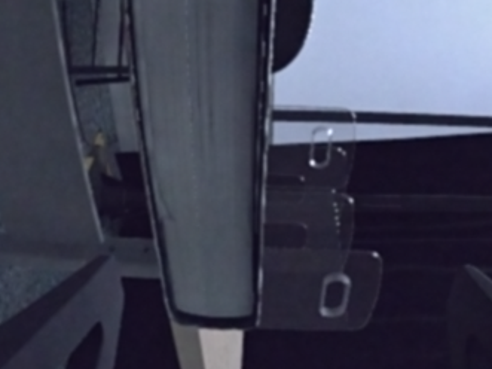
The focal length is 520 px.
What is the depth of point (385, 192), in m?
2.048
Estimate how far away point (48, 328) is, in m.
0.073
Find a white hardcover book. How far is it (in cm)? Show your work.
Location: (217, 81)
Opposite edges: (135, 106), (268, 112)
Apparent span = sqrt((268 - 135)^2 + (112 - 106)^2) = 133 px
Actual span ≈ 3.9 cm
Depth = focal length * actual span / apparent span = 520 * 3.9 / 133 = 15.2 cm
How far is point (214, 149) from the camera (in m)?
0.160
